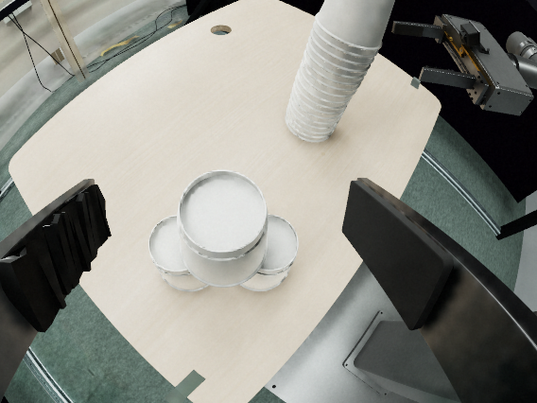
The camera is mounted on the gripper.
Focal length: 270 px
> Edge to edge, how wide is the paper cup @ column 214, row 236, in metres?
0.062 metres.
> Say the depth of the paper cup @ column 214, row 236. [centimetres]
17.8 centimetres.
